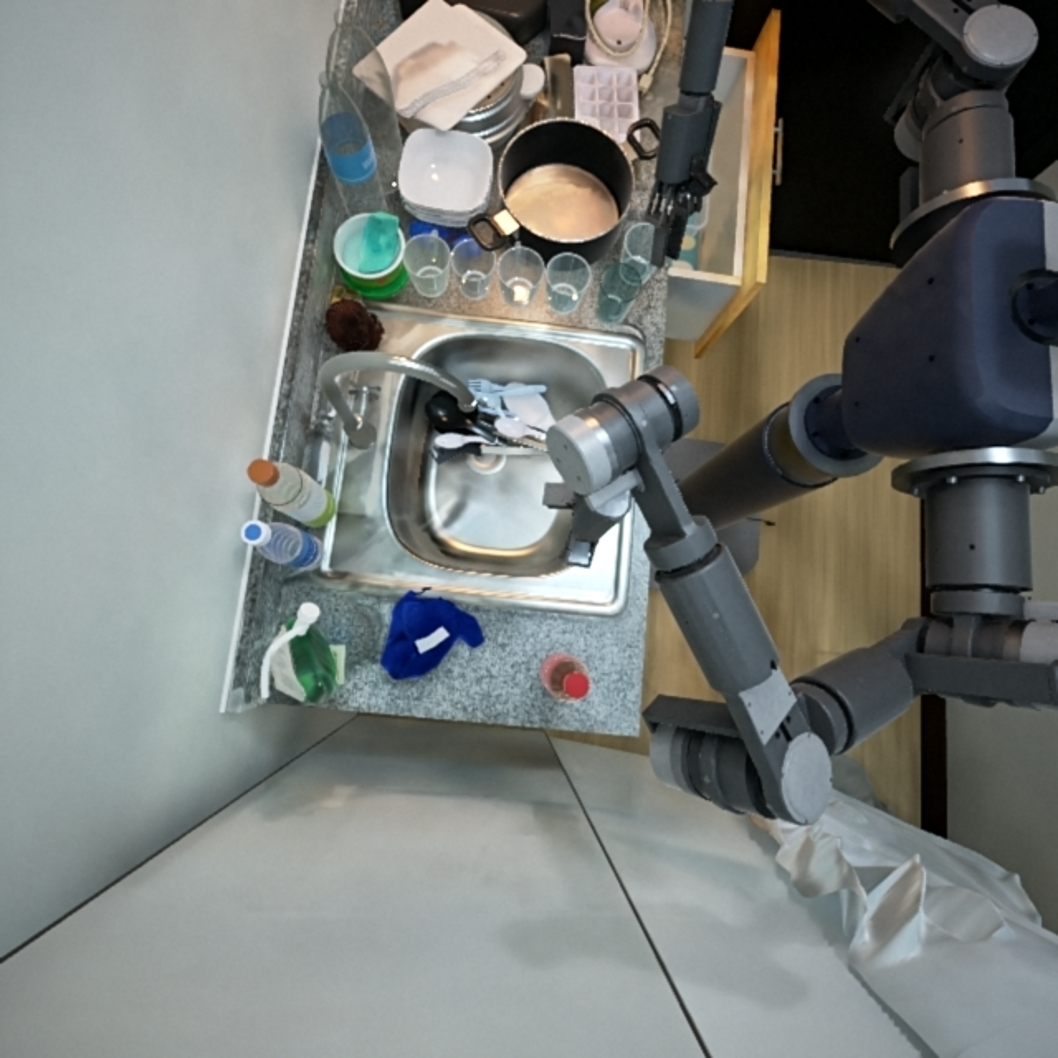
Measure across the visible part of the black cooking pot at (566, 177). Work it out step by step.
True size ≈ 24.2 cm
Opposite edges: (502, 154), (626, 211)
Size in the image = sqrt((626 - 502)^2 + (211 - 154)^2) = 136 px
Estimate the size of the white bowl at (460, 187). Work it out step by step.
True size ≈ 15.2 cm
Opposite edges: (400, 163), (488, 178)
Size in the image = sqrt((488 - 400)^2 + (178 - 163)^2) = 89 px
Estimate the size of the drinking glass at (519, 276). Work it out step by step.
True size ≈ 8.9 cm
Opposite edges: (502, 294), (540, 256)
Size in the image = sqrt((540 - 502)^2 + (294 - 256)^2) = 54 px
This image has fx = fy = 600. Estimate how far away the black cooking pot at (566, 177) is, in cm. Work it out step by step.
Depth = focal length * true size / size in the image = 600 * 24.2 / 136 = 106.8 cm
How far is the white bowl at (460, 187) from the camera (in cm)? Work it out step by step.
Depth = focal length * true size / size in the image = 600 * 15.2 / 89 = 102.5 cm
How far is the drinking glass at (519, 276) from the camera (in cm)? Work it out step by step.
Depth = focal length * true size / size in the image = 600 * 8.9 / 54 = 98.9 cm
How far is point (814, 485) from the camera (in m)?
1.144
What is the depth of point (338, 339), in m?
0.976
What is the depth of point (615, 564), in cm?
101.8
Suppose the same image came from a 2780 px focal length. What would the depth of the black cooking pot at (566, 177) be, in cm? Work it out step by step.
Depth = focal length * true size / size in the image = 2780 * 24.2 / 136 = 494.7 cm
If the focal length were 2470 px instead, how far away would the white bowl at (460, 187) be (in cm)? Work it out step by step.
Depth = focal length * true size / size in the image = 2470 * 15.2 / 89 = 421.8 cm
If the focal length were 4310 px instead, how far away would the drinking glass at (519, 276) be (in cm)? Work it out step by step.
Depth = focal length * true size / size in the image = 4310 * 8.9 / 54 = 710.4 cm
